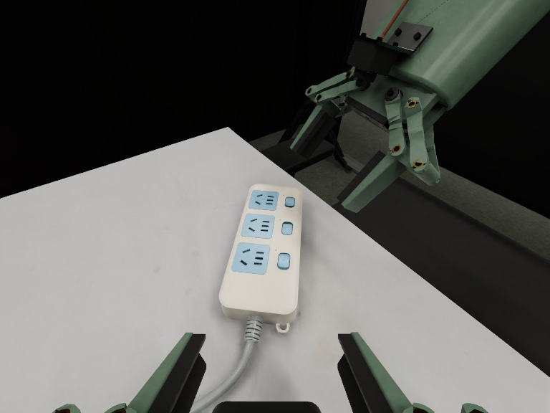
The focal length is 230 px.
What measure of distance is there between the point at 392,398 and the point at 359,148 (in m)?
1.697

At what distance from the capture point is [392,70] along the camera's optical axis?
0.177m

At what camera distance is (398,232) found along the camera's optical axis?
54.6cm

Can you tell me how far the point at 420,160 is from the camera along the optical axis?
0.498 feet

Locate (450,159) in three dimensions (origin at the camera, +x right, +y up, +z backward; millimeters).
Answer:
(452, 121, -605)

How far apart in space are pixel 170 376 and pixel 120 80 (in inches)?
53.58

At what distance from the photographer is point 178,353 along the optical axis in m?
0.118

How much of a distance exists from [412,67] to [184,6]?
48.39 inches

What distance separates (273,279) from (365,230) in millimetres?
397

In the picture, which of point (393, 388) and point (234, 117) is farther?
point (234, 117)

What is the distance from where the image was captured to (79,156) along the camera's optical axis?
1.034 metres

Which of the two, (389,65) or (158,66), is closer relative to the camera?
(389,65)

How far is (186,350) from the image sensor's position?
4.81 inches

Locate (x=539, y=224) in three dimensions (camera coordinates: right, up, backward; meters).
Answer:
(1.294, -0.089, -1.147)

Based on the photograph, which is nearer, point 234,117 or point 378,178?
point 378,178

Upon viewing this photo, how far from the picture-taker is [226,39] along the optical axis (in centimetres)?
118.9

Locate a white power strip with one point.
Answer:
(265,221)

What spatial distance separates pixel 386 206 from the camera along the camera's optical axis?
60.6 centimetres
